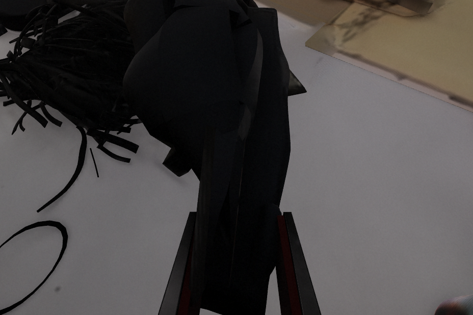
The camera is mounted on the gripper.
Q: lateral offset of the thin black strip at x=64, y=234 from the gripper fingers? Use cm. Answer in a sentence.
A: The left-right offset of the thin black strip at x=64, y=234 with respect to the end effector is 20.6 centimetres to the left.
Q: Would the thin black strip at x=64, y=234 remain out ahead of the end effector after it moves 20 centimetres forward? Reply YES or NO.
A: NO
